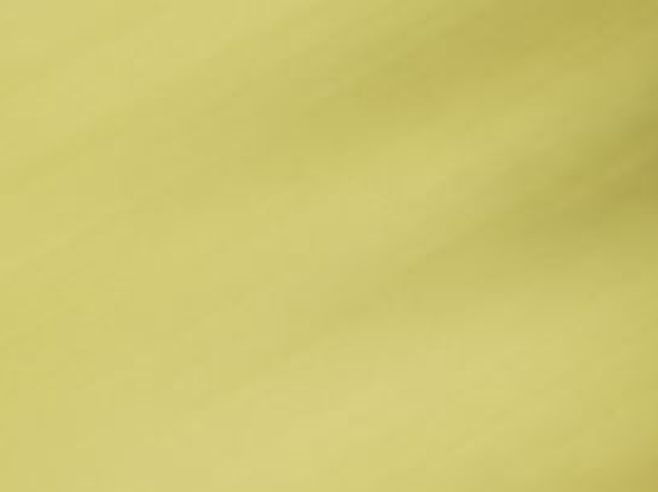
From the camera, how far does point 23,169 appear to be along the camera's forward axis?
94.7 cm

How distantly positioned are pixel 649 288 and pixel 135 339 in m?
0.08

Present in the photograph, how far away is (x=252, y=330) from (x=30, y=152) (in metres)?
0.05

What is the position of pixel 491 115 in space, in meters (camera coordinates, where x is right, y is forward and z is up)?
(0.027, 0.952, 0.022)

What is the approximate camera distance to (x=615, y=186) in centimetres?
94.2

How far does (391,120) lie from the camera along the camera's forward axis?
37.46 inches

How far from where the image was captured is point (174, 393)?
919 mm

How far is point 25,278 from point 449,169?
0.07m

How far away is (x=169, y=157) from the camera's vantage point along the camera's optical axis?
94.8 centimetres

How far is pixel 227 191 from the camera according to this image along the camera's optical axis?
943 millimetres

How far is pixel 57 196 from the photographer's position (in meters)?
0.94

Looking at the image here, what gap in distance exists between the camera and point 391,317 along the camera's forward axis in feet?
3.04

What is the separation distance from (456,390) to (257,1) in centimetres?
8.8

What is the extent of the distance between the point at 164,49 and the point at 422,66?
1.71 inches

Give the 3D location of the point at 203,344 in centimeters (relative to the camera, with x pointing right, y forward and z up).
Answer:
(-2.0, 92.5, -1.6)

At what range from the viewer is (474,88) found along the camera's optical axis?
95.5 cm

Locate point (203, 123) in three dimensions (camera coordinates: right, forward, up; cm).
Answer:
(-2.1, 95.2, 2.0)
